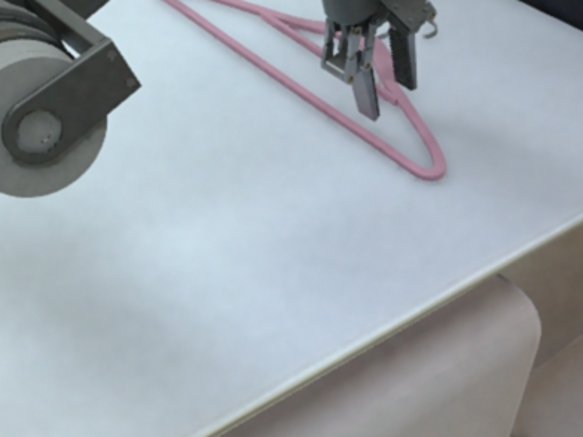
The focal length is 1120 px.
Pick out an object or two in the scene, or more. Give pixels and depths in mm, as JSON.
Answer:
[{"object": "hanger", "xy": [387, 78], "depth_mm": 1060}]

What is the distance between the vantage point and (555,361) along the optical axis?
128.7 cm

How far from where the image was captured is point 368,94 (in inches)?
37.24

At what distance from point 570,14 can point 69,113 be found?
0.79m

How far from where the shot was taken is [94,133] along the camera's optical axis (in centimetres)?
56.1

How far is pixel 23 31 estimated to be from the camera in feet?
1.83

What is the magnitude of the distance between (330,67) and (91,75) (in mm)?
399

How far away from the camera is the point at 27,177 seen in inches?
21.72

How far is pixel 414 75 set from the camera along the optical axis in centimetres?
97.7

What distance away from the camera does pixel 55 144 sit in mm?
549

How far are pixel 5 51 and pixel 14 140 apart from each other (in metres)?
0.04

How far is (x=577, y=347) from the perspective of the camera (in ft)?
4.29

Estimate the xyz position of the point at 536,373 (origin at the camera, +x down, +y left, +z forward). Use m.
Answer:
(0.174, -0.274, 1.271)

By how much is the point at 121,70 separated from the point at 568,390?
0.84 m

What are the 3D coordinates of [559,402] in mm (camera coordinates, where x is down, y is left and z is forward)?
(198, -290, 1227)
